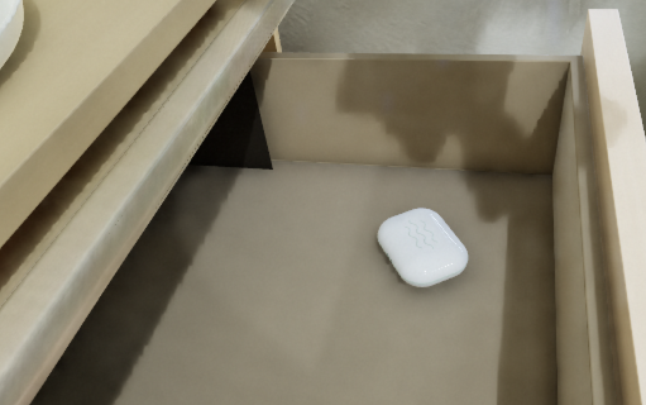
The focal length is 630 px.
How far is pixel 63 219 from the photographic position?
0.263 metres

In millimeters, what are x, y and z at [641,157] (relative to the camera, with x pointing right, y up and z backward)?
(146, 21, -285)

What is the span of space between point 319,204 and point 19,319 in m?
0.267

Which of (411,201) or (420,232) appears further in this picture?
(411,201)

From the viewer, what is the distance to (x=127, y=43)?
0.297 meters

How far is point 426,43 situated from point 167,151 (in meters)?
0.335

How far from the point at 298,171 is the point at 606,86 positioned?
0.237 meters

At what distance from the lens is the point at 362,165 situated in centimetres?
48.9

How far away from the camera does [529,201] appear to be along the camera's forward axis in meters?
0.434

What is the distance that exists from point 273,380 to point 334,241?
113mm

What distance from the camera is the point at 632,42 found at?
511mm

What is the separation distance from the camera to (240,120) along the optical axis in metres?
0.474

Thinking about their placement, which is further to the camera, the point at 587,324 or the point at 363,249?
the point at 363,249

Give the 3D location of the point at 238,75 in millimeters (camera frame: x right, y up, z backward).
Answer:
(-48, 72, -360)

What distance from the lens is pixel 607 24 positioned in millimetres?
383

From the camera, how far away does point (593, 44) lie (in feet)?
1.203

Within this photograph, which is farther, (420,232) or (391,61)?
(391,61)
